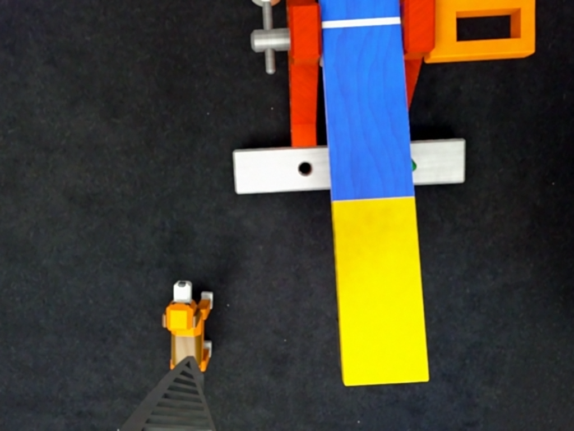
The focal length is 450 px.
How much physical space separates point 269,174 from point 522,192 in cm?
11.3

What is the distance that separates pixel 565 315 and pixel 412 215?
0.122m

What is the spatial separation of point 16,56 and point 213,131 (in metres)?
0.088

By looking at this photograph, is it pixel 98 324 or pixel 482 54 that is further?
pixel 98 324

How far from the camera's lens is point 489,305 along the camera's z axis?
21.0 cm

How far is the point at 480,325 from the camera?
0.212 m

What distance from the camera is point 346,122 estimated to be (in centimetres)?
14.6

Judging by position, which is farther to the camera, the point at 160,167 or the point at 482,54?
the point at 160,167

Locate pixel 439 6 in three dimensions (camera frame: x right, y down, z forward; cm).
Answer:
(5.1, -7.0, 15.3)

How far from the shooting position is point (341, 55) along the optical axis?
148mm

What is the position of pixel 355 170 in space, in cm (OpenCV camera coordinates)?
(2.2, -1.4, 14.5)

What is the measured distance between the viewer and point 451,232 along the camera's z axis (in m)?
0.205

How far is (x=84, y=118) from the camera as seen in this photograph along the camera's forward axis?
19.5cm

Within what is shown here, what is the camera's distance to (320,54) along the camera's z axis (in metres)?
0.147

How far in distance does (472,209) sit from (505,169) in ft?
0.072

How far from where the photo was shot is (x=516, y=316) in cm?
21.1
